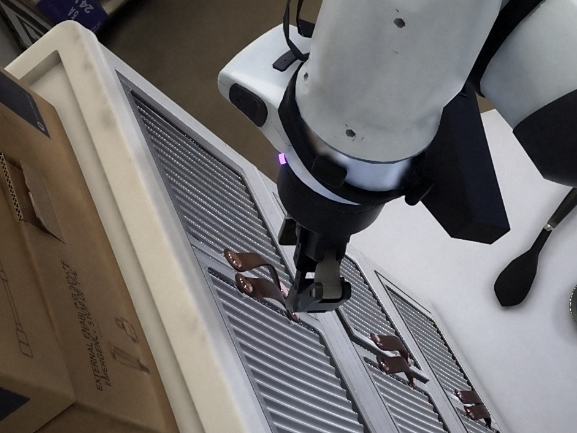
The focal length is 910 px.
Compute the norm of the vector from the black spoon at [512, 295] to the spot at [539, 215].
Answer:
0.135 m
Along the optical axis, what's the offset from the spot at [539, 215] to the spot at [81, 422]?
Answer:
-0.882 m
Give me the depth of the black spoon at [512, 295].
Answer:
1.330 m
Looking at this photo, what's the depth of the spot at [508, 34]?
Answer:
0.473 m
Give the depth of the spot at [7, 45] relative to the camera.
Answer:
2.363 m
